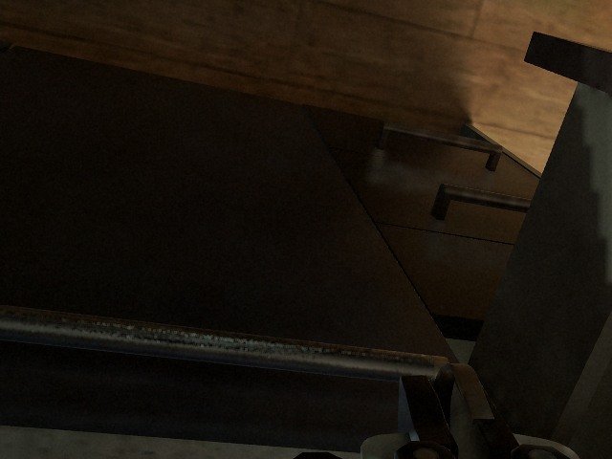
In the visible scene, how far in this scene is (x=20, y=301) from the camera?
0.324m

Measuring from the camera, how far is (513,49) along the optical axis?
1.103 m

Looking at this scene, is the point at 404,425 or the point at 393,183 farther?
the point at 393,183

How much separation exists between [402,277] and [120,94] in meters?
0.474

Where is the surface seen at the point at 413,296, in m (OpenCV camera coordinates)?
(0.075, 0.047, 0.440)

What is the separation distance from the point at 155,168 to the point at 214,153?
0.097 m

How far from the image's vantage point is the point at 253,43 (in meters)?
1.034

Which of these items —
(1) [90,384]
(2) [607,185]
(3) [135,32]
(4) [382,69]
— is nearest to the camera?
(1) [90,384]

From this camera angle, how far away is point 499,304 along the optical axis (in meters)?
0.390

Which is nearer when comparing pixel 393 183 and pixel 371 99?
pixel 393 183

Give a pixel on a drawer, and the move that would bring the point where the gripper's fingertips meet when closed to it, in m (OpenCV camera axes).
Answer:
(334, 131), offset (0.004, -0.179, 0.692)

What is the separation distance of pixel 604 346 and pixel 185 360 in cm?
20.2

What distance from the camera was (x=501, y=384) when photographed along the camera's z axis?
375 millimetres

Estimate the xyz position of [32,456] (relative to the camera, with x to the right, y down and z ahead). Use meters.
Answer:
(-0.094, 0.078, 0.218)

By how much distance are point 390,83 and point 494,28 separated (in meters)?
0.199

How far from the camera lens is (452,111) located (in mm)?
1133

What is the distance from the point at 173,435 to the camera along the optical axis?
0.262 m

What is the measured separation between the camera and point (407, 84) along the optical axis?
1101mm
